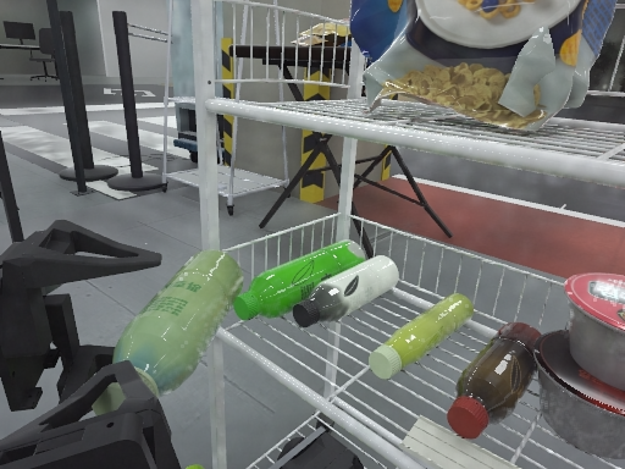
Q: which is deeper the wheeled rack at (241, 183) or the white rack at (387, 133)
A: Probably the wheeled rack.
Q: From the camera, how far is the noodle bowl at (564, 384) in millimeters?
A: 366 millimeters, roughly.
Q: The folding table at (416, 188) is less than 2600 millimeters from camera, true?
A: yes
